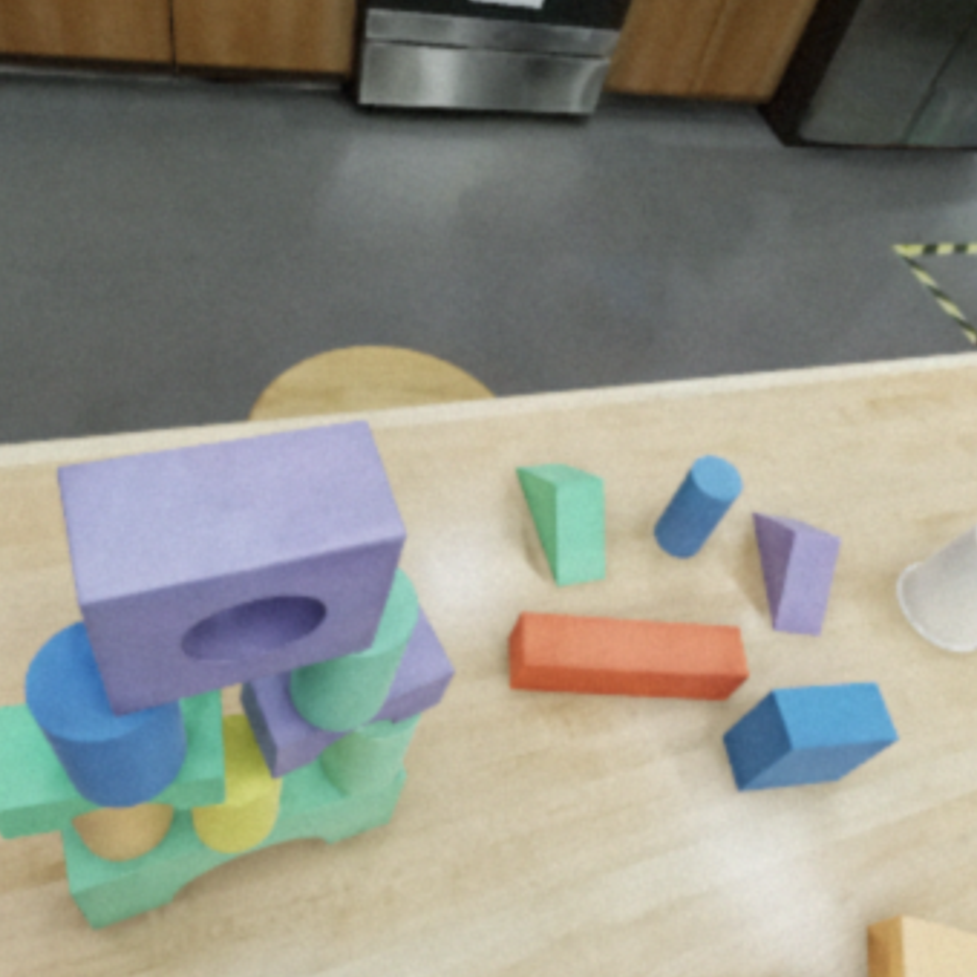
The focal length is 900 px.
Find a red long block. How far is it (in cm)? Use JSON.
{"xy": [655, 667], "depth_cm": 56.8}
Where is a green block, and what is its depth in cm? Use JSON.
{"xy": [569, 505], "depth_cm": 62.3}
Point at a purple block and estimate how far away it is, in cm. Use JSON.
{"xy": [162, 583], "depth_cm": 20.1}
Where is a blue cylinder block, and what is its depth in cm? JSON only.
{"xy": [125, 756], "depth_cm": 26.6}
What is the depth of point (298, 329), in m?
2.012
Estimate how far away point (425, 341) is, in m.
2.092
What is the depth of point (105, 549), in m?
0.202
